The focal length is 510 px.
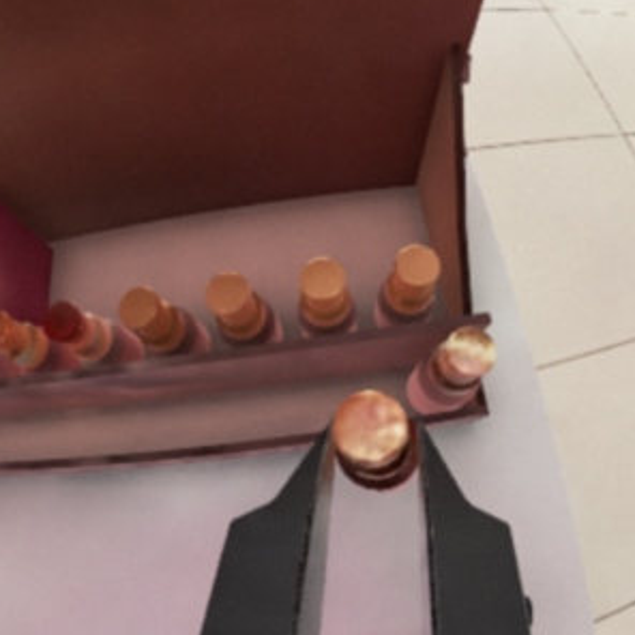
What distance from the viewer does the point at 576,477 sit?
0.866 meters

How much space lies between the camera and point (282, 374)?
0.158 m

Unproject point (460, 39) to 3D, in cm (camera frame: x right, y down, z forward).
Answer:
(3.7, -7.7, 12.2)

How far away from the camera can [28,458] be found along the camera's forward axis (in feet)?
0.559

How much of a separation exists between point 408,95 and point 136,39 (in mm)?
82

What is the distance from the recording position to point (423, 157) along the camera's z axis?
17.7 centimetres

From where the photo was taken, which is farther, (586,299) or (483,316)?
(586,299)

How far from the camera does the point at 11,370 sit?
17.3 cm

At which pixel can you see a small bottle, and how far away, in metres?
[391, 449], 0.080 metres

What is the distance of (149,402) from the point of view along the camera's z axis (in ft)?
0.574

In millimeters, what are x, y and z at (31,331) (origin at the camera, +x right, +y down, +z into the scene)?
(-96, 5, 151)

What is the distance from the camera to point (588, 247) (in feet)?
3.350

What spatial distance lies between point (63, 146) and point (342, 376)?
12.2 cm

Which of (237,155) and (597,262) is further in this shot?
(597,262)

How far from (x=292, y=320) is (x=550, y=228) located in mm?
1029

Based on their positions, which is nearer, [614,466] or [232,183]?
[232,183]

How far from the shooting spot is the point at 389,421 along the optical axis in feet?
0.266

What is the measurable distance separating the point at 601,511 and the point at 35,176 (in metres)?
1.040
